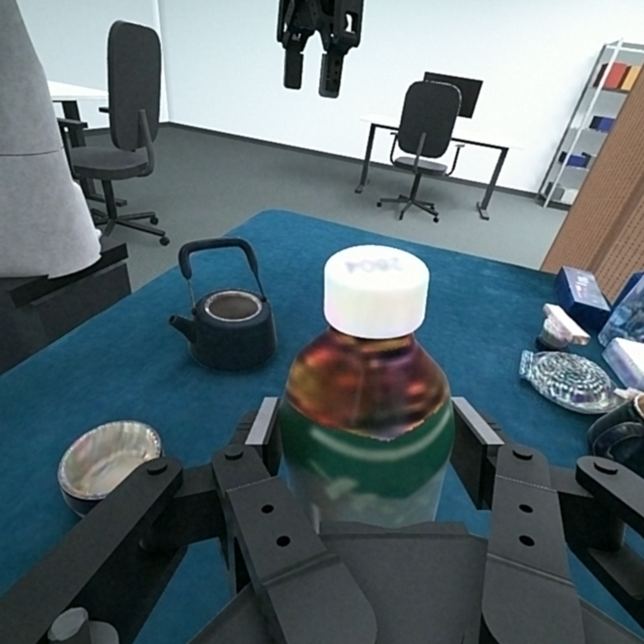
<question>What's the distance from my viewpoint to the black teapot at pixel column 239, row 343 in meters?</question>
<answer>0.367 m</answer>
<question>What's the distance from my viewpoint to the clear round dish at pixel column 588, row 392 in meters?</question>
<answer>0.394 m</answer>
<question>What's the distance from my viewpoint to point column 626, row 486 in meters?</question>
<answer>0.086 m</answer>
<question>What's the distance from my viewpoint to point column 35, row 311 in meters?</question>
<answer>0.446 m</answer>
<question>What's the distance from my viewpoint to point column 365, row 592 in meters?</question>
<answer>0.062 m</answer>
